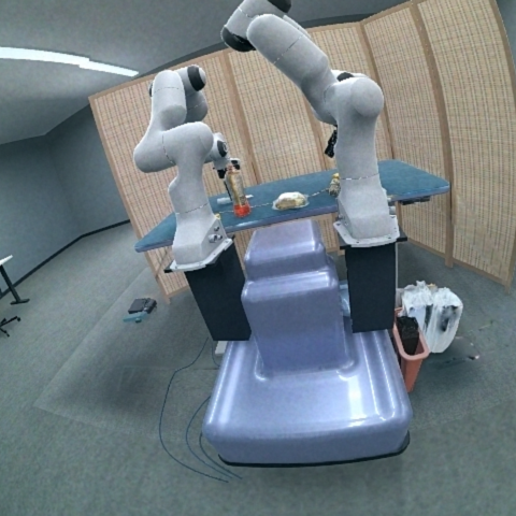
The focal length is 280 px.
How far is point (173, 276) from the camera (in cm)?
212.6
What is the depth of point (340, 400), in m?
0.637
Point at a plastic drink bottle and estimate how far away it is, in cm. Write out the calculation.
Pixel: (237, 188)
Endpoints: (229, 163), (243, 215)
Span in pixels = sqrt((243 - 229)**2 + (215 - 163)**2) = 54 px
Actual span ~ 21.5 cm
Distance from the camera = focal length * actual span / span in pixels = 280 * 21.5 / 54 = 111.5 cm
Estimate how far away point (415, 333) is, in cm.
85.0
